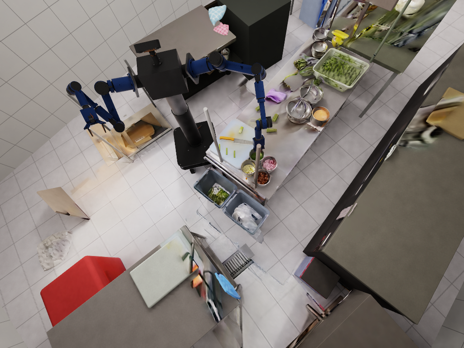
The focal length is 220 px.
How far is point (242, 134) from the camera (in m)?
1.95
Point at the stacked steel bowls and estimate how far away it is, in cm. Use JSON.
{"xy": [316, 53], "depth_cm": 212.2}
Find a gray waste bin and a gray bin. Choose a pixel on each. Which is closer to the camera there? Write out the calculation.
Gray waste bin: pixel (215, 186), depth ≈ 250.5 cm
Gray bin: pixel (245, 204), depth ≈ 218.4 cm
Comparison: 218.4 < 250.5
Answer: gray bin
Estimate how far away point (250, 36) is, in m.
2.60
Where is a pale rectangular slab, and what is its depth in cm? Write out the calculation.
Location: (151, 286)
Edge pixels: (139, 290), (188, 252)
Size in pixels = √((188 - 139)² + (290 - 252)²) = 62 px
Actual size ≈ 44.3 cm
Distance = focal length · actual size / size in pixels = 220 · 44.3 / 62 = 157.2 cm
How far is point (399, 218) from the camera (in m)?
1.69
